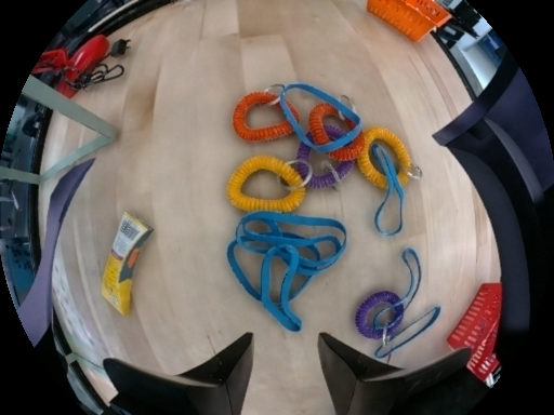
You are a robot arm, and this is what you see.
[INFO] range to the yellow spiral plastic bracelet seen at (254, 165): 131 millimeters.
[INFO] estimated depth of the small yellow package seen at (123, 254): 116 millimeters.
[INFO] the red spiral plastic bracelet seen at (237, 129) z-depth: 134 millimeters.
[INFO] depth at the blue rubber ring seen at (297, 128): 130 millimeters.
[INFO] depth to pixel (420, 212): 140 millimeters.
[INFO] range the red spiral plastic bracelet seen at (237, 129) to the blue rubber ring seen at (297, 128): 44 millimeters.
